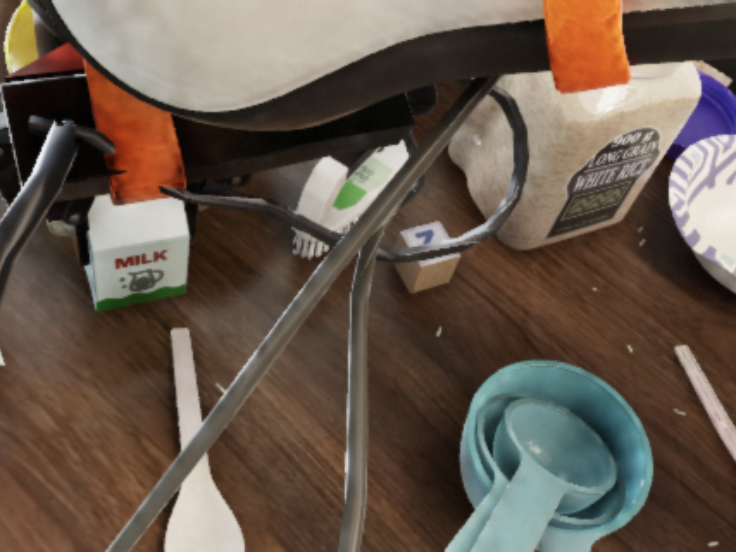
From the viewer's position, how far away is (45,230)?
53.7cm

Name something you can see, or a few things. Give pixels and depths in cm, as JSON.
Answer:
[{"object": "blue measuring scoop", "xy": [566, 457], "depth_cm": 49.3}]

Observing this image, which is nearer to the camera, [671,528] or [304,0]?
[304,0]

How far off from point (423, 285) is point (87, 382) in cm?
20.0

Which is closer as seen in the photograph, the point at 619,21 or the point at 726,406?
the point at 619,21

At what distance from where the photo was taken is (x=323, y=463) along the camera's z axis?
1.585 ft

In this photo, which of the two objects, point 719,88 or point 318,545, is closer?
point 318,545

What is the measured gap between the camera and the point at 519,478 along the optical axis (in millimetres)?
429

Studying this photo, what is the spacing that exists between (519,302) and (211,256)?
18.9 cm

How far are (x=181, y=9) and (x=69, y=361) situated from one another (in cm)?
33.6

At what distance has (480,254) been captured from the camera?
1.934 feet

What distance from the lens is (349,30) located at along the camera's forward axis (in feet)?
0.630

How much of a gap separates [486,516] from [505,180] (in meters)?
0.231

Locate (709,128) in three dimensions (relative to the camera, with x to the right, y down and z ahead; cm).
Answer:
(25.7, -11.1, 70.5)

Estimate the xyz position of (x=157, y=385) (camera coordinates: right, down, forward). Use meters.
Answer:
(-0.111, 0.058, 0.492)

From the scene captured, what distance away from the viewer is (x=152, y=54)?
0.668 feet

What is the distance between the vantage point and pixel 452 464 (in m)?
0.497

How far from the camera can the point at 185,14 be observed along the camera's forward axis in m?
0.193
